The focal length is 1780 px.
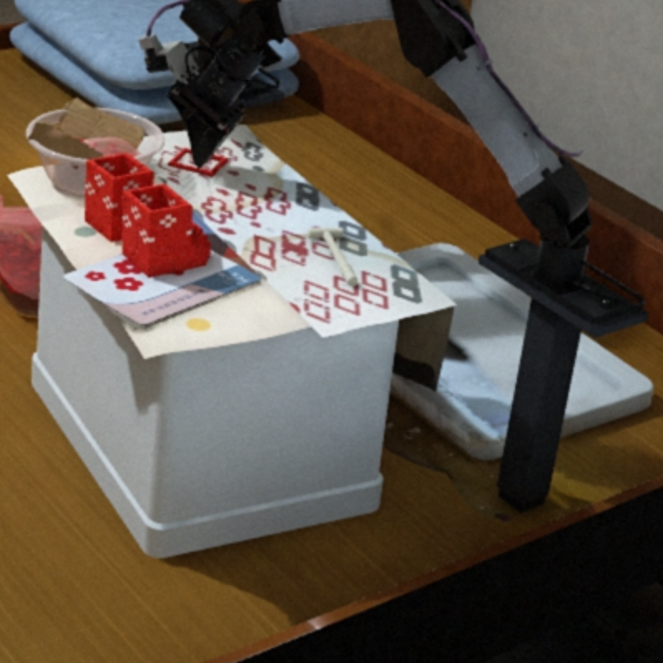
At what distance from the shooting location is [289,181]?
101.50 inches

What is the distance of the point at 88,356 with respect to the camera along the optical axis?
2429 mm

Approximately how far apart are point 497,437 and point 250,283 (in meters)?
0.510

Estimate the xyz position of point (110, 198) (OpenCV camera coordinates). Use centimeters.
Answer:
(-28.8, -17.3, 232.9)

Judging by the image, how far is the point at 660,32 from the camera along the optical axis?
13.838 feet

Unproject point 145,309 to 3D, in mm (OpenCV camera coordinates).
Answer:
(-229, -27, 2199)

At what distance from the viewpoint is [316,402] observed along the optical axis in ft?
7.632

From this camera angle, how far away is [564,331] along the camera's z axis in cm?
236.6

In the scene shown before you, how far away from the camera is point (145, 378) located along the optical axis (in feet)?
7.387

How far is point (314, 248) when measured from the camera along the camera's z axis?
7.880 ft

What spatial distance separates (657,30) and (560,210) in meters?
2.086

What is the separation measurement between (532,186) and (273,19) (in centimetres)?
41.8

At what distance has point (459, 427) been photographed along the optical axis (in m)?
2.616

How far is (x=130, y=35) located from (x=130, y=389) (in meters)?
1.371

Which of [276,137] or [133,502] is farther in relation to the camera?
[276,137]

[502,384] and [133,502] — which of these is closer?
[133,502]

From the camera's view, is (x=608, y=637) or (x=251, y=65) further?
(x=608, y=637)
